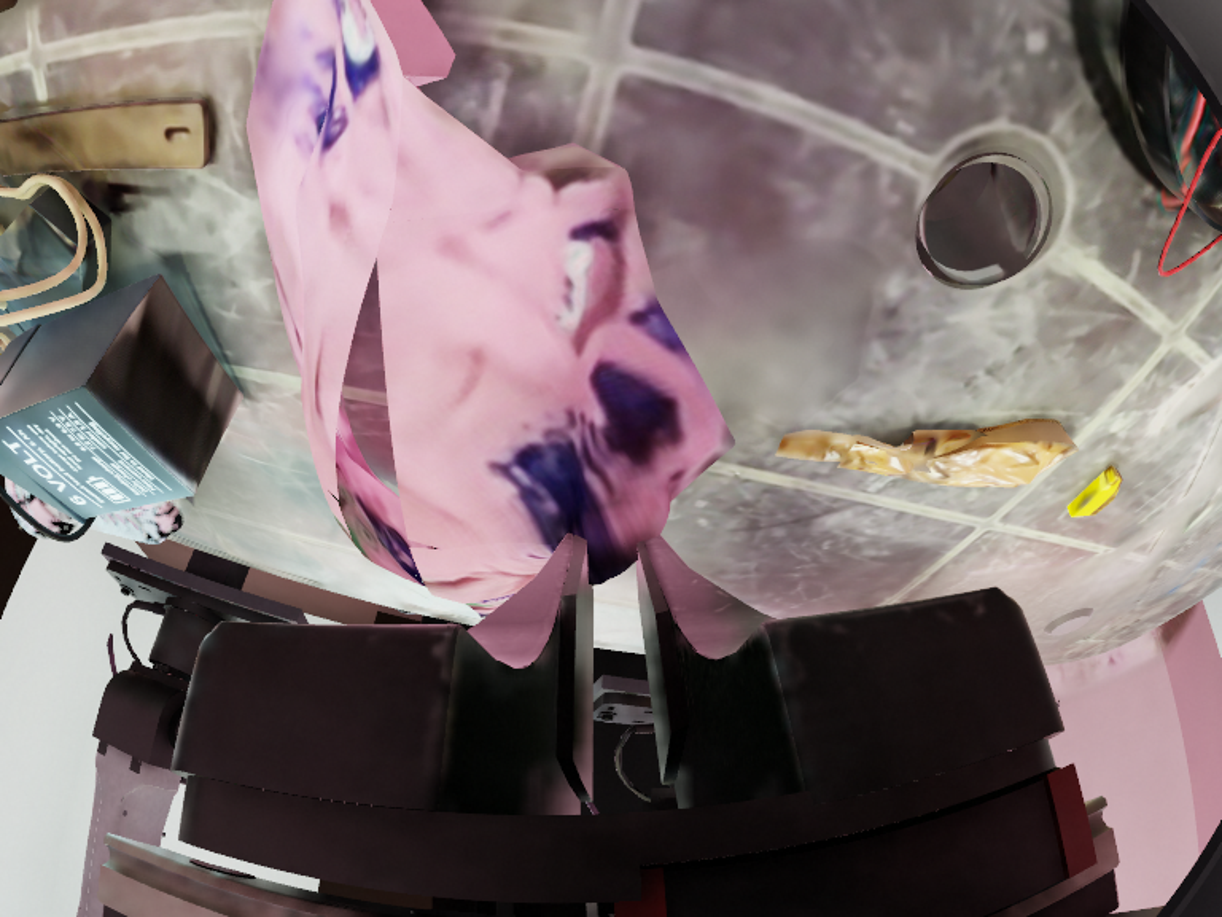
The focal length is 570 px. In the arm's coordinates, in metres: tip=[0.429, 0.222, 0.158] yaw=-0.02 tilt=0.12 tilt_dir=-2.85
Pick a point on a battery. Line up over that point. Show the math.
Battery: pixel (145, 378)
Where the gripper would land: (622, 347)
Gap right in the image ≈ -0.164 m
Gap up in the image ≈ 0.027 m (measured in the arm's xy plane; from this camera angle, the point appears below the landing spot)
Image right, in the arm's axes = (cos(yaw), sin(yaw)) = (cos(-0.02), sin(-0.02)) = (1.000, -0.020)
Image up, in the arm's axes = (-sin(yaw), cos(yaw)) = (0.020, 1.000)
Move = gap right × image right + gap up × image up = -0.164 × (1.000, -0.020) + 0.027 × (0.020, 1.000) = (-0.163, 0.030) m
Target = tip + move = (0.429, 0.222) + (-0.163, 0.030) = (0.266, 0.252) m
Distance to move = √((-0.163)² + 0.030²) = 0.166 m
Already lined up (within 0.02 m)? 0.166 ≥ 0.02, so no
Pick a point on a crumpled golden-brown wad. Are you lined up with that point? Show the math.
Crumpled golden-brown wad: pixel (1031, 456)
Where the gripper would land: (622, 347)
Gap right in the image ≈ 0.168 m
Gap up in the image ≈ -0.029 m
Image right, in the arm's axes = (cos(yaw), sin(yaw)) = (cos(-0.02), sin(-0.02)) = (1.000, -0.020)
Image up, in the arm's axes = (-sin(yaw), cos(yaw)) = (0.020, 1.000)
Move = gap right × image right + gap up × image up = 0.168 × (1.000, -0.020) + (-0.029) × (0.020, 1.000) = (0.167, -0.032) m
Target = tip + move = (0.429, 0.222) + (0.167, -0.032) = (0.596, 0.190) m
Distance to move = √(0.167² + (-0.032)²) = 0.170 m
Lined up (within 0.02 m)? 0.170 ≥ 0.02, so no
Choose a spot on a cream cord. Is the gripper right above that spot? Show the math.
Cream cord: pixel (61, 187)
Where the gripper would land: (622, 347)
Gap right in the image ≈ -0.195 m
Gap up in the image ≈ 0.097 m
Image right, in the arm's axes = (cos(yaw), sin(yaw)) = (cos(-0.02), sin(-0.02)) = (1.000, -0.020)
Image up, in the arm's axes = (-sin(yaw), cos(yaw)) = (0.020, 1.000)
Move = gap right × image right + gap up × image up = -0.195 × (1.000, -0.020) + 0.097 × (0.020, 1.000) = (-0.193, 0.101) m
Target = tip + move = (0.429, 0.222) + (-0.193, 0.101) = (0.236, 0.323) m
Distance to move = √((-0.193)² + 0.101²) = 0.218 m
Lined up (within 0.02 m)? 0.218 ≥ 0.02, so no
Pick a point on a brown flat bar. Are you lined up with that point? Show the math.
Brown flat bar: pixel (94, 131)
Where the gripper would land: (622, 347)
Gap right in the image ≈ -0.173 m
Gap up in the image ≈ 0.110 m
Image right, in the arm's axes = (cos(yaw), sin(yaw)) = (cos(-0.02), sin(-0.02)) = (1.000, -0.020)
Image up, in the arm's axes = (-sin(yaw), cos(yaw)) = (0.020, 1.000)
Move = gap right × image right + gap up × image up = -0.173 × (1.000, -0.020) + 0.110 × (0.020, 1.000) = (-0.171, 0.113) m
Target = tip + move = (0.429, 0.222) + (-0.171, 0.113) = (0.258, 0.335) m
Distance to move = √((-0.171)² + 0.113²) = 0.205 m
Lined up (within 0.02 m)? 0.205 ≥ 0.02, so no
